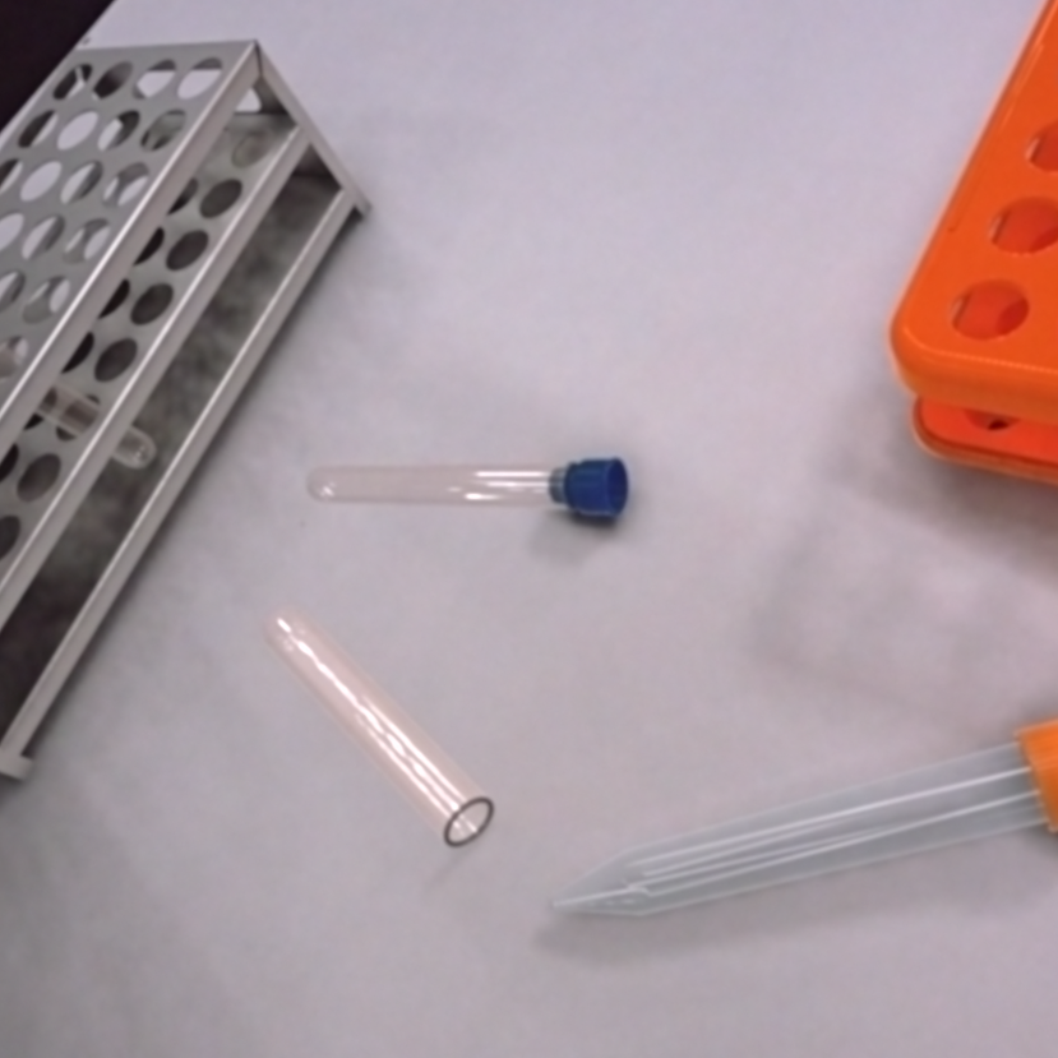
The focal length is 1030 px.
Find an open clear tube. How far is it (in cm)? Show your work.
Location: (289, 628)
Endpoints: (355, 742), (395, 703)
Apparent span = √((395 − 355)² + (742 − 703)²) = 56 px
True span ≈ 1.5 cm
Depth = focal length × true span ÷ apparent span = 1030 × 1.5 ÷ 56 = 27.6 cm
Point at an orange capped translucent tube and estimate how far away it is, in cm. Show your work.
Location: (710, 858)
Endpoints: (784, 806), (802, 877)
Apparent span = √((802 − 784)² + (877 − 806)²) = 73 px
True span ≈ 1.5 cm
Depth = focal length × true span ÷ apparent span = 1030 × 1.5 ÷ 73 = 21.2 cm
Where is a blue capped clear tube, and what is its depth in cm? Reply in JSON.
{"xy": [454, 481], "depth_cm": 30.3}
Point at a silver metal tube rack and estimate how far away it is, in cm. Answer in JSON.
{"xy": [3, 568], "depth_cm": 31.5}
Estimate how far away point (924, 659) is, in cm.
24.0
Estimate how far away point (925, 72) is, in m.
0.317
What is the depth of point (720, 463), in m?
0.286
